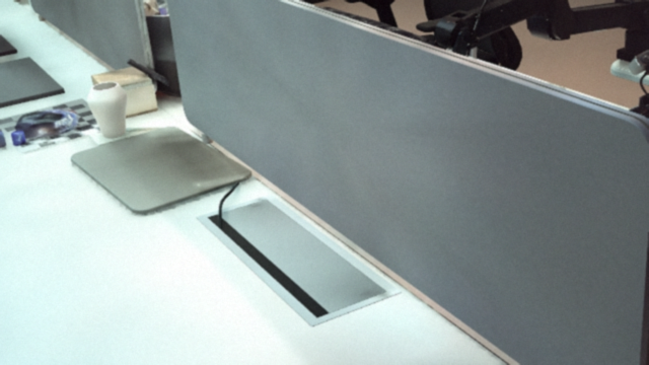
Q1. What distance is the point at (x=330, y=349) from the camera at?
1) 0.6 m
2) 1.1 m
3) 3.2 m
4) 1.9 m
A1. 2) 1.1 m

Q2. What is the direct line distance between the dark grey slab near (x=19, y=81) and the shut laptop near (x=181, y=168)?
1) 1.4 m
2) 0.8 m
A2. 2) 0.8 m

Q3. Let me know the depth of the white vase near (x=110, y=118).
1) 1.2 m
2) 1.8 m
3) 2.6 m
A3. 2) 1.8 m

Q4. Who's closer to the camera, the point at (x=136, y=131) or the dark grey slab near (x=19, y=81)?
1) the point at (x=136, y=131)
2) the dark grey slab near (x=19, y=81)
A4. 1) the point at (x=136, y=131)

